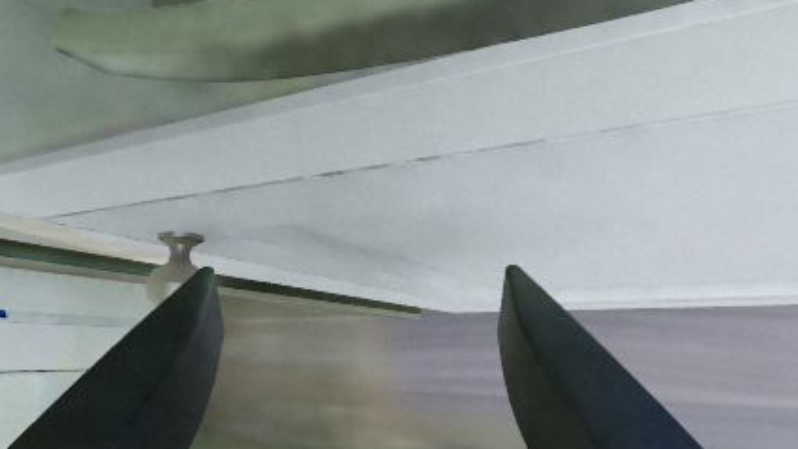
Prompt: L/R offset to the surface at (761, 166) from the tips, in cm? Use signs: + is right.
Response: 11.4

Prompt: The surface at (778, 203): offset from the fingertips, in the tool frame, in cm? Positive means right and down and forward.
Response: (18.1, 5.2, 14.2)

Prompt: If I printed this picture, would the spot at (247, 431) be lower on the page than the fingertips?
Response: Yes

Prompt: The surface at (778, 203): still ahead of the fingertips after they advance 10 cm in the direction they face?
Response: Yes

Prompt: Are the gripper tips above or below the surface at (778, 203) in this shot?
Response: Below

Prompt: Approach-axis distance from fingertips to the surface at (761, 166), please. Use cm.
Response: 6.5

